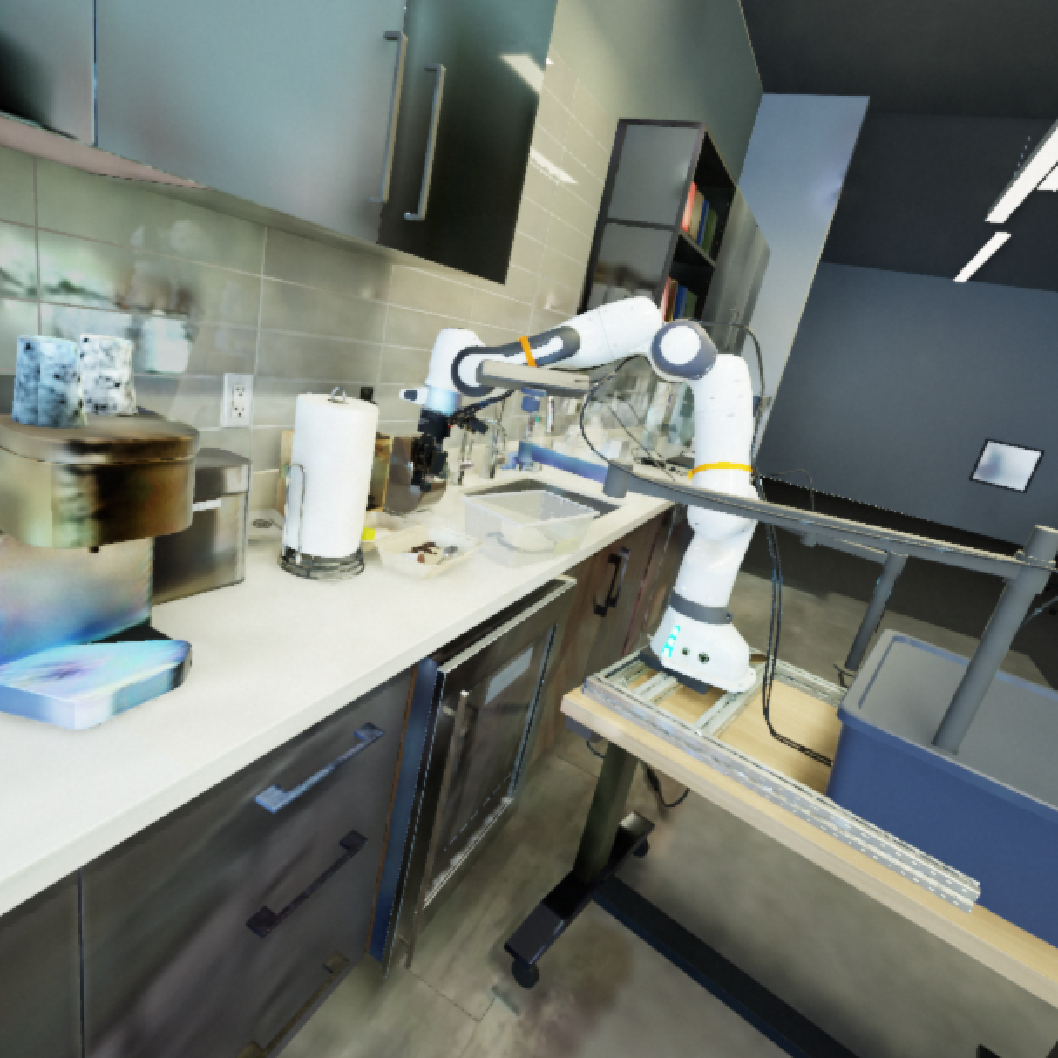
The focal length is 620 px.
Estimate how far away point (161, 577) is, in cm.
96.1
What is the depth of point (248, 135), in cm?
78.3
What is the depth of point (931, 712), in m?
1.021
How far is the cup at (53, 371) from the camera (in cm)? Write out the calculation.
Real size ≈ 8.9 cm
Endpoints: (49, 428), (56, 338)
Size in pixels = √((56 − 49)² + (428 − 338)²) = 90 px
Depth = focal length × real size / size in pixels = 620 × 8.9 / 90 = 61.3 cm
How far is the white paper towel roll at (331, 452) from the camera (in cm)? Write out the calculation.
Real size ≈ 30.0 cm
Endpoints: (319, 555), (339, 395)
Size in pixels = √((339 − 319)² + (555 − 395)²) = 161 px
Depth = focal length × real size / size in pixels = 620 × 30.0 / 161 = 115.5 cm
